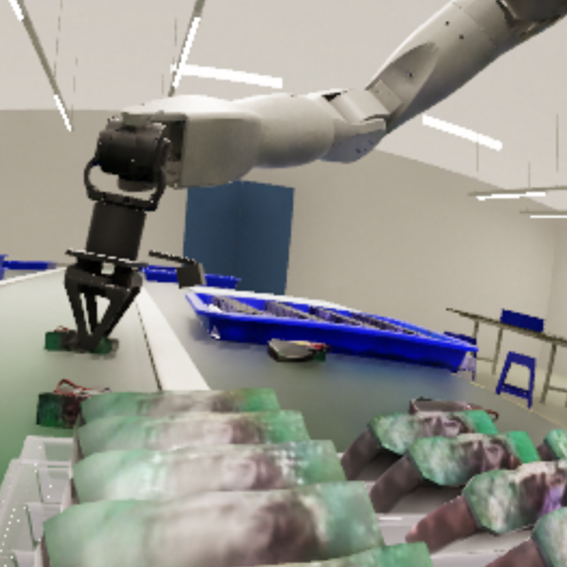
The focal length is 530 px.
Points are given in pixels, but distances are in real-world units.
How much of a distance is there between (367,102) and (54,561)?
843 mm

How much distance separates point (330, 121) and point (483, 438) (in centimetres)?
61.5

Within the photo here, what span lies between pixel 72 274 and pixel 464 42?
68.1 centimetres

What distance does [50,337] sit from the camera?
522mm

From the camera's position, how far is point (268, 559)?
96 millimetres

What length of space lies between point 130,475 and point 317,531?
0.05m

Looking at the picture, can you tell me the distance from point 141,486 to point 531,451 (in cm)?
17.2

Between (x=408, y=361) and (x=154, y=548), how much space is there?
2.324 ft

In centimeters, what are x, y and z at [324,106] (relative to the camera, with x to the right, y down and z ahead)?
(7.2, -26.1, 76.3)

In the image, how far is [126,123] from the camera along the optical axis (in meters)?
0.52

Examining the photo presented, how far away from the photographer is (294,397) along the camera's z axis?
1.441ft

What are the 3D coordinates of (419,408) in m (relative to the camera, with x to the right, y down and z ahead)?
(0.111, 0.092, 0.408)

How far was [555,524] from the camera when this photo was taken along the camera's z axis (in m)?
0.13

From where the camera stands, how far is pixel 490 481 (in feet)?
0.51

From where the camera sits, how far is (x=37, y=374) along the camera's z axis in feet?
1.36

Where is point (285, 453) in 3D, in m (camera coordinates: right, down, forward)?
(0.001, 0.046, 0.141)

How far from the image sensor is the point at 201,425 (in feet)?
0.51

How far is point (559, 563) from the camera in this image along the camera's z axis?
4.79 inches
